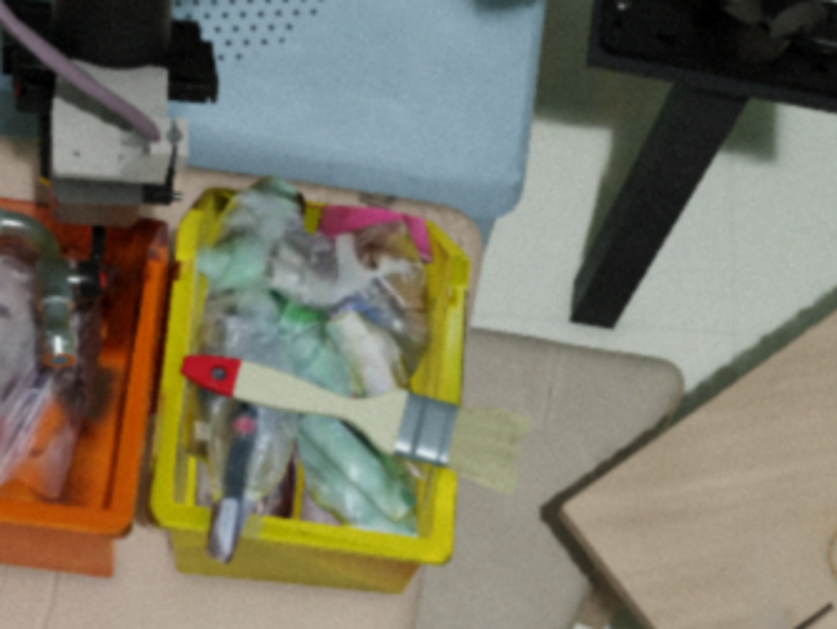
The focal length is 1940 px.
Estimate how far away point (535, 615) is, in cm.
159.1
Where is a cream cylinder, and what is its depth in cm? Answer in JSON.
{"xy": [352, 344], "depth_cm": 108.2}
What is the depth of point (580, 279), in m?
1.791
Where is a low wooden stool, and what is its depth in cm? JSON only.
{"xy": [705, 567], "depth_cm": 146.5}
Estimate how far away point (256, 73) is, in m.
1.408
